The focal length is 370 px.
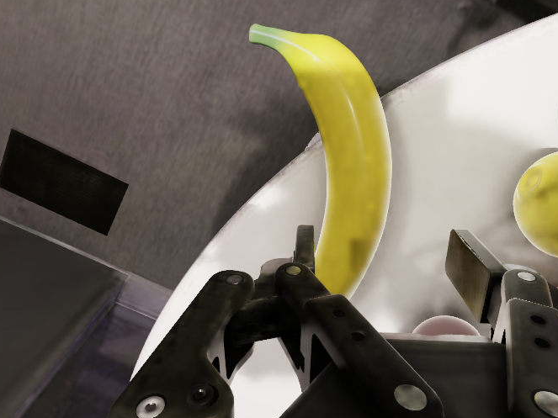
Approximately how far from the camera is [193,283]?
265mm

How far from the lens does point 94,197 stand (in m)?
1.398

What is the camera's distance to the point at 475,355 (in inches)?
3.46

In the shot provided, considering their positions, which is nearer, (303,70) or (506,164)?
(303,70)

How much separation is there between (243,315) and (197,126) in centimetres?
124.3

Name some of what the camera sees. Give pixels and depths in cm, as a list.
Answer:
- yellow banana (360,197): 19.4 cm

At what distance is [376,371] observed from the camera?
0.076 m

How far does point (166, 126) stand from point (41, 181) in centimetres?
52.5

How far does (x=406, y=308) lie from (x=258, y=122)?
1.083 metres

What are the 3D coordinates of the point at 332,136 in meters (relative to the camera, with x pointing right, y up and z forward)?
(0.027, 0.037, 0.190)

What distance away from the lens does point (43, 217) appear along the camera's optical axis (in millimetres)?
1442

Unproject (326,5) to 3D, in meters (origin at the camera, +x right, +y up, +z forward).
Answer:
(0.144, 0.622, 1.134)

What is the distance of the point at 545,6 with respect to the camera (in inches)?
43.33

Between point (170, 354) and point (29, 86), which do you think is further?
point (29, 86)

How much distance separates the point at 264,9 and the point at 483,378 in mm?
1253

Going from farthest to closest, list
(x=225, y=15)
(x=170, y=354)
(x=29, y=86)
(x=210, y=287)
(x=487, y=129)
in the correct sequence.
(x=29, y=86) → (x=225, y=15) → (x=487, y=129) → (x=210, y=287) → (x=170, y=354)

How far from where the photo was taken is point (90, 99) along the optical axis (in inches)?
50.22

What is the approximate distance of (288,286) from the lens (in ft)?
0.368
